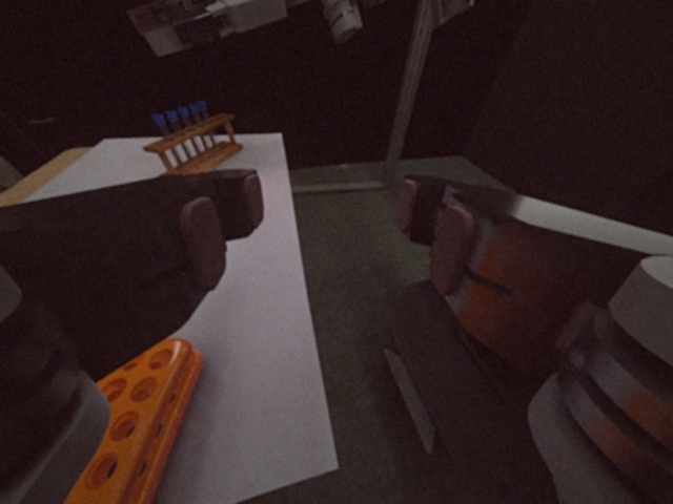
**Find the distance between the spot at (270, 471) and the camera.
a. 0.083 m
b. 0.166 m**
b. 0.166 m

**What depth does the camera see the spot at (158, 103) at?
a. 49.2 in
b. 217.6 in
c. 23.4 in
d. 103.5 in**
a. 49.2 in

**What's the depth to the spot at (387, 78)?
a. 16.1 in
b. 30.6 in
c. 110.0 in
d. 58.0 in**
d. 58.0 in

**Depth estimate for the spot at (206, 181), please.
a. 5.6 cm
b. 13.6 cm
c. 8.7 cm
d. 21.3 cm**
c. 8.7 cm

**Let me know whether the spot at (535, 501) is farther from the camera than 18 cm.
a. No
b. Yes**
b. Yes

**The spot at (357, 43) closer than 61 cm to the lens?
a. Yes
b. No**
b. No

